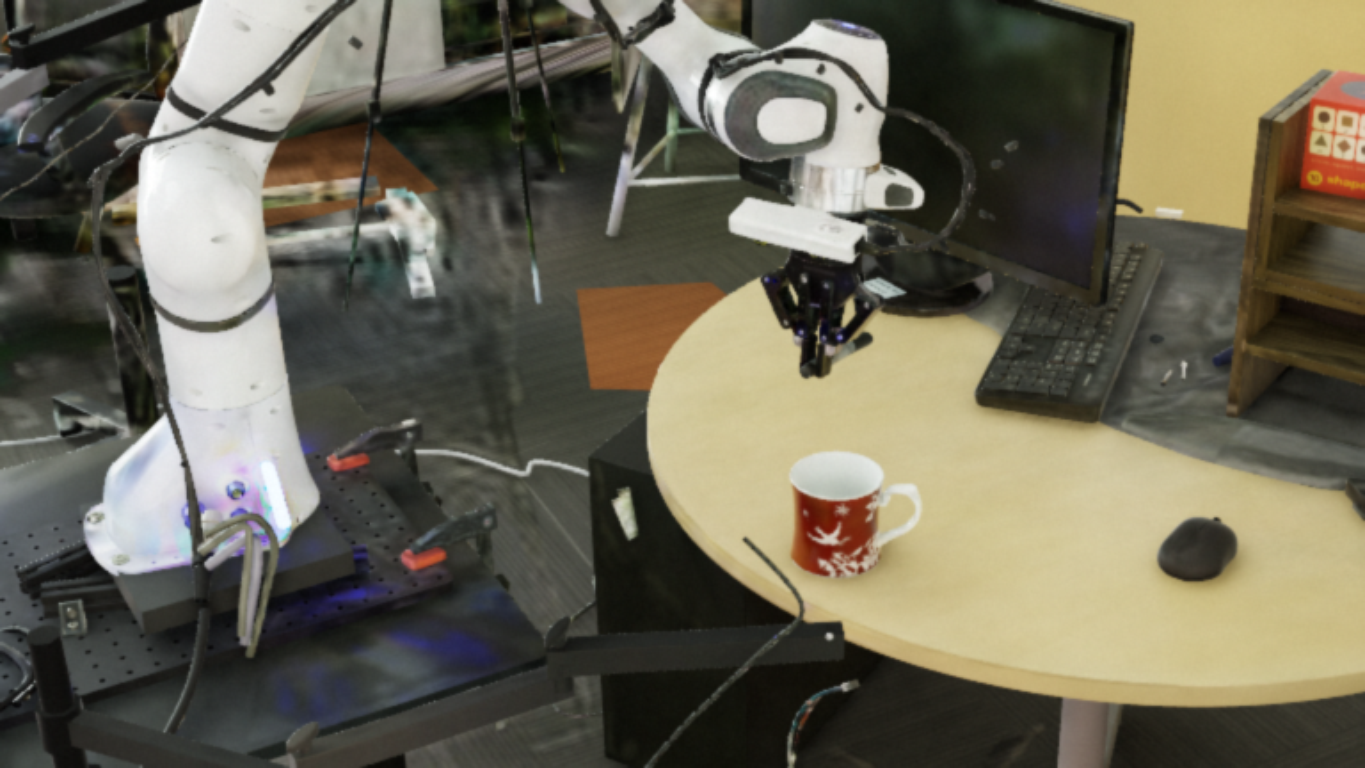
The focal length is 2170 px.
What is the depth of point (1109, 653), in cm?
200.9
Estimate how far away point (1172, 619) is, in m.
2.055
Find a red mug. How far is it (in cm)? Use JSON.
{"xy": [850, 530], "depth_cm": 210.7}
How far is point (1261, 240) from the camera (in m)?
2.285
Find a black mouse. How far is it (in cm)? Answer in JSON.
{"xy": [1205, 555], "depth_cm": 211.1}
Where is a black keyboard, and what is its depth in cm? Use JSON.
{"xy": [1029, 372], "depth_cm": 244.5}
